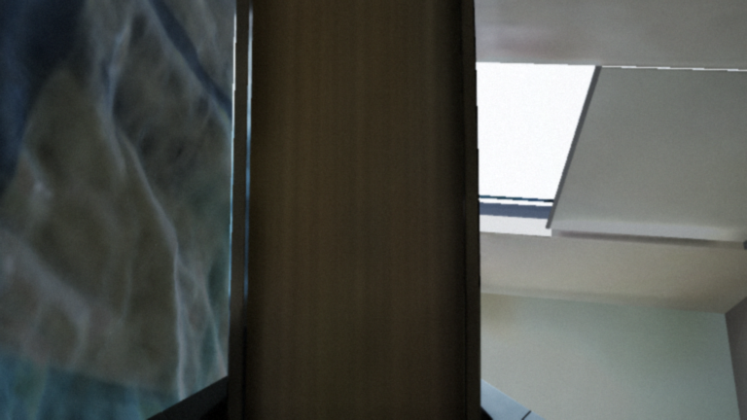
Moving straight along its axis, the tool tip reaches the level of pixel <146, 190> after 12.7 centimeters.
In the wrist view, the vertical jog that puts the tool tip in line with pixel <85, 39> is 8.4 centimeters up.
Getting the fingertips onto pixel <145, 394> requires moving 10.5 centimeters to the left, 7.7 centimeters down and 9.2 centimeters forward.
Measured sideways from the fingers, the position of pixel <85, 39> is 10.8 centimeters to the left.
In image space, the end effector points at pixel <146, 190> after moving up.
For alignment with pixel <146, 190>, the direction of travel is left.
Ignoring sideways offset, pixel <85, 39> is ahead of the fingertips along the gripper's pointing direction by 9.8 centimeters.
